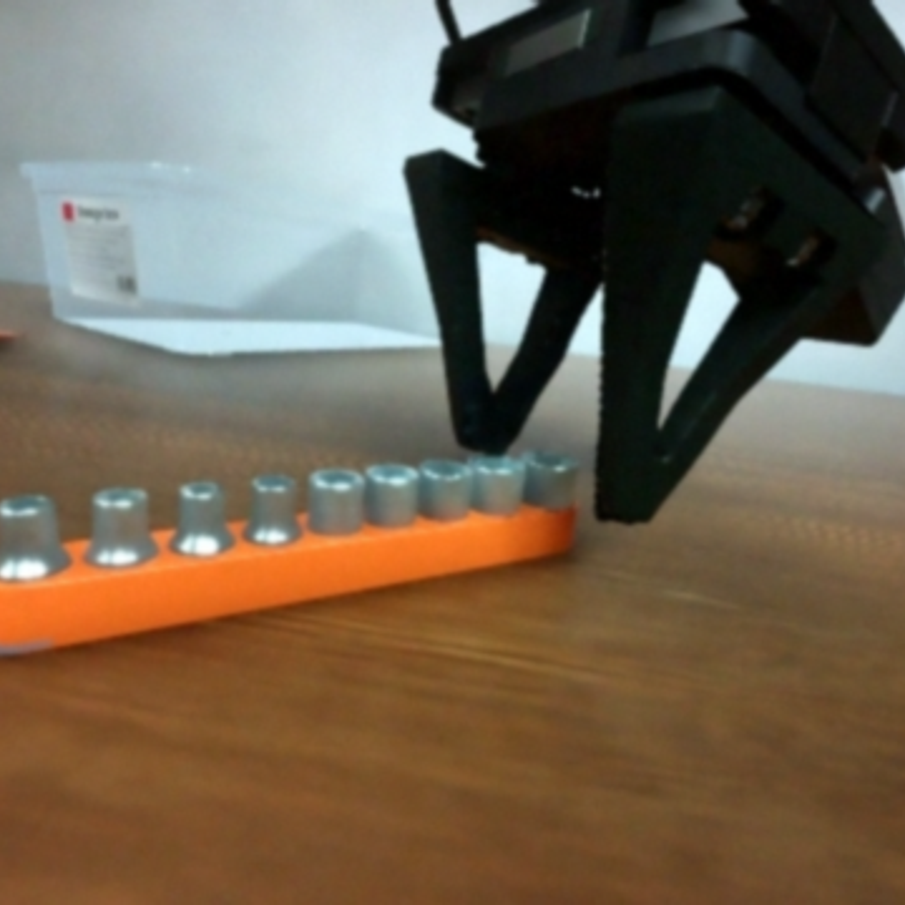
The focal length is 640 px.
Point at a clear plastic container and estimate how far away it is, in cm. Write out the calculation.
Location: (139, 277)
Edges: (231, 175), (231, 354)
Size in pixels = 354 - 175 = 179 px
True size ≈ 10.1 cm
Distance from the camera = focal length × true size / size in pixels = 640 × 10.1 / 179 = 36.1 cm
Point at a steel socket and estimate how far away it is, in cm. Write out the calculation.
Location: (36, 526)
Edges: (28, 495), (28, 580)
Size in pixels = 580 - 495 = 85 px
True size ≈ 1.4 cm
Distance from the camera = focal length × true size / size in pixels = 640 × 1.4 / 85 = 10.5 cm
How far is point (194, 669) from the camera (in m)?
0.101
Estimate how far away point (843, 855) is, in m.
0.081
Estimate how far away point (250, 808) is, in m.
0.077
